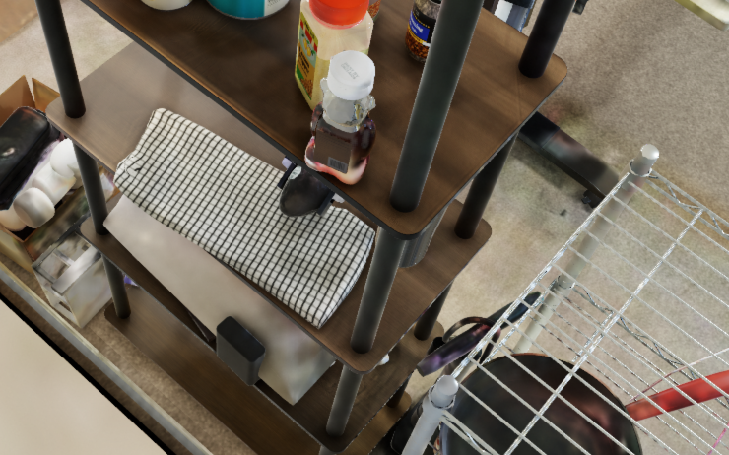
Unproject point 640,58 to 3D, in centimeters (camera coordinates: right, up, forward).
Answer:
(70.4, 43.1, 245.5)

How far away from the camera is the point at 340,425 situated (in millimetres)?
1471

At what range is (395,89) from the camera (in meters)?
0.999

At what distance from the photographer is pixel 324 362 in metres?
1.532

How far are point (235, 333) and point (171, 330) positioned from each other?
1.747 feet

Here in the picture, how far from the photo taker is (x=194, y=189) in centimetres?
130.2

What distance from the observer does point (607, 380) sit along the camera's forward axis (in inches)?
79.45

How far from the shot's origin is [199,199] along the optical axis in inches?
51.01

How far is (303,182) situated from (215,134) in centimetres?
19.4

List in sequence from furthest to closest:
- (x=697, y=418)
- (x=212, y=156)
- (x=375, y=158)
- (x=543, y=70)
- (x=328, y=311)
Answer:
1. (x=697, y=418)
2. (x=212, y=156)
3. (x=328, y=311)
4. (x=543, y=70)
5. (x=375, y=158)

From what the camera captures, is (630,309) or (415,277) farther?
(630,309)

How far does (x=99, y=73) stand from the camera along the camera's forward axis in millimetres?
1395

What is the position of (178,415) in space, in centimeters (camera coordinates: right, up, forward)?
(-37.2, -37.6, 190.8)

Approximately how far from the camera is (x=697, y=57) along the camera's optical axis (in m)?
2.474

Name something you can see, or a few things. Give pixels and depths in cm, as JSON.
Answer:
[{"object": "checked cloth", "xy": [194, 159], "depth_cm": 132.6}, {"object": "dark rounded block", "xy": [232, 350], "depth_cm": 147.1}]

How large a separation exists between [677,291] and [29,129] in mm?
1420

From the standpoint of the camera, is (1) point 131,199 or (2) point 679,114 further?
(2) point 679,114

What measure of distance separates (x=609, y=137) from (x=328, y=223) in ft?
4.037
